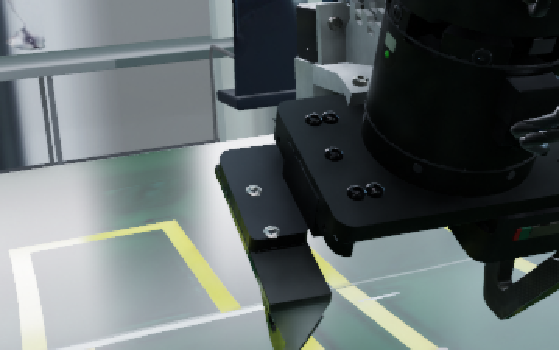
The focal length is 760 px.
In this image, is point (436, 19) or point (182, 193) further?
point (182, 193)

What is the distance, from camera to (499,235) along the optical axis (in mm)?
246

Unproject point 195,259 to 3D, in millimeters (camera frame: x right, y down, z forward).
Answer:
(-89, 89, 808)

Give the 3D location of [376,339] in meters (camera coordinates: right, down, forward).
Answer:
(0.077, 0.132, 0.621)

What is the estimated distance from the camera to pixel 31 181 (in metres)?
1.155

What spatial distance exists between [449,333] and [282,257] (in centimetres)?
41.3

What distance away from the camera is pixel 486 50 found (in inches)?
8.07

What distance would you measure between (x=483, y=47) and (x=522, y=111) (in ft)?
0.068

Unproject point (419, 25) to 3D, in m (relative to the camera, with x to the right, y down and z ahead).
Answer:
(0.040, -0.042, 0.218)

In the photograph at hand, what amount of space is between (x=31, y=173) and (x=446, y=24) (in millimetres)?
1080

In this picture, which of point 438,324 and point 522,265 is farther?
point 522,265

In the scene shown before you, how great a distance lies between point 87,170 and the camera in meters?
1.200

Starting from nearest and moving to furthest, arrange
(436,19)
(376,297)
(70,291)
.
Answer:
1. (436,19)
2. (376,297)
3. (70,291)

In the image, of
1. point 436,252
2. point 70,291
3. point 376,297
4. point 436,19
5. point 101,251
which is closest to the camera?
point 436,19

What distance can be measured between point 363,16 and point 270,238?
0.104 metres

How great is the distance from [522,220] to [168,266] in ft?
1.920

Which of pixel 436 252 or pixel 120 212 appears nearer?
pixel 436 252

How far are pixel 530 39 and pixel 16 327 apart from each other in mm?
573

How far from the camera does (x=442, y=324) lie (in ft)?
2.104

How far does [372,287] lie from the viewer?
28.29 inches

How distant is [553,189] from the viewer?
24.6 cm

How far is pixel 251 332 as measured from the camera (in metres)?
0.643

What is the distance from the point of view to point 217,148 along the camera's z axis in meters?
1.293
